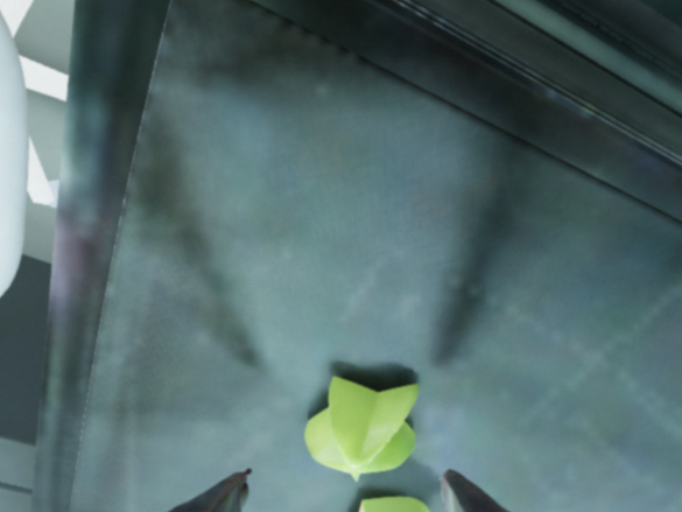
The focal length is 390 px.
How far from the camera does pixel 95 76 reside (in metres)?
0.107

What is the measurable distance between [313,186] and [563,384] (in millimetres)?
124

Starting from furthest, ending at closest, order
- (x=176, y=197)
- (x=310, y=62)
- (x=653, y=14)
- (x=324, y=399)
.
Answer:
(x=324, y=399) > (x=176, y=197) > (x=310, y=62) > (x=653, y=14)

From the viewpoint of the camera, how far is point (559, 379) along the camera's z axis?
14.4 cm

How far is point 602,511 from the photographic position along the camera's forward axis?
185 millimetres

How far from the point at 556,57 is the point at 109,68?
0.109m

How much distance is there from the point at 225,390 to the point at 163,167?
0.091 meters

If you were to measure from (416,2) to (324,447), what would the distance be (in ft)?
0.474

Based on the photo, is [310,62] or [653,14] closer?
[653,14]

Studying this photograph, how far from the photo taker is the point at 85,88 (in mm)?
109

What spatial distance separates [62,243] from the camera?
5.29 inches

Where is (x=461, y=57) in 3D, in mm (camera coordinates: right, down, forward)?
(31, -51, 94)

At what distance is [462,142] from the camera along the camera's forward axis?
104 mm

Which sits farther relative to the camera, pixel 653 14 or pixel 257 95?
pixel 257 95

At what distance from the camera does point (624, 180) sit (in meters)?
0.105

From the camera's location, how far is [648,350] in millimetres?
133

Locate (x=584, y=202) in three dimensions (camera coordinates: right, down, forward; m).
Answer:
(0.074, -0.016, 0.108)
